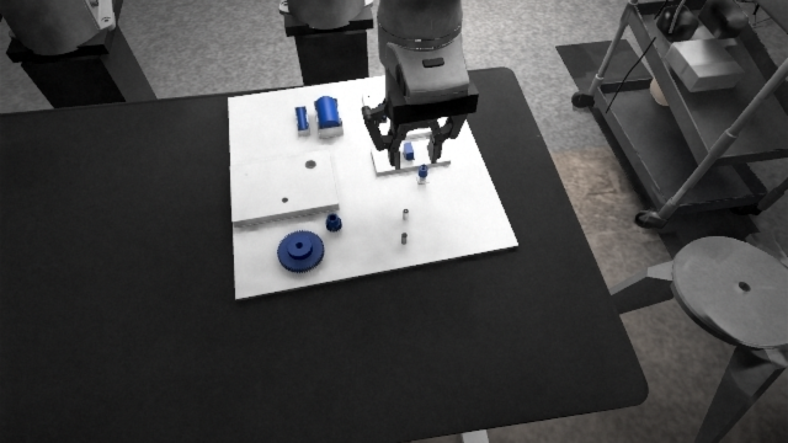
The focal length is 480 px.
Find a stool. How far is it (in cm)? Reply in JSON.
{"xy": [736, 311], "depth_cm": 95.0}
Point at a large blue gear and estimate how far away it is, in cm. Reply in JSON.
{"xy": [291, 255], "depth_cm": 62.7}
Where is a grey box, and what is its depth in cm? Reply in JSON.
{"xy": [691, 55], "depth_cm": 139.3}
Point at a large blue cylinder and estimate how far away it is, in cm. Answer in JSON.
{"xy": [329, 107], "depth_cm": 76.0}
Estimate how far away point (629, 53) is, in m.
2.100
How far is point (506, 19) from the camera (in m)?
2.248
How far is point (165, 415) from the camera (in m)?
0.540
